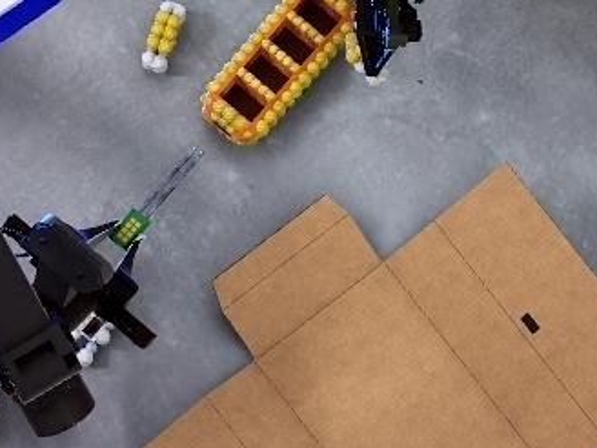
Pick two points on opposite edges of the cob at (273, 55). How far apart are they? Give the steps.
Actual span ≈ 7.3 cm
Edge pixels: (251, 36), (309, 87)
Span in pixels = √((309 - 251)² + (87 - 36)²) = 77 px
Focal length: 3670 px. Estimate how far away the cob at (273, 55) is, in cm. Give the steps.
Distance = focal length · actual span / span in pixels = 3670 · 7.3 / 77 = 347.9 cm
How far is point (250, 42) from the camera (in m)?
3.432
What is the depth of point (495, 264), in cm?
342.0
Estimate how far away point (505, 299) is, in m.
3.423
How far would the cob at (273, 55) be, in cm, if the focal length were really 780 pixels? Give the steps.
Distance = focal length · actual span / span in pixels = 780 · 7.3 / 77 = 73.9 cm
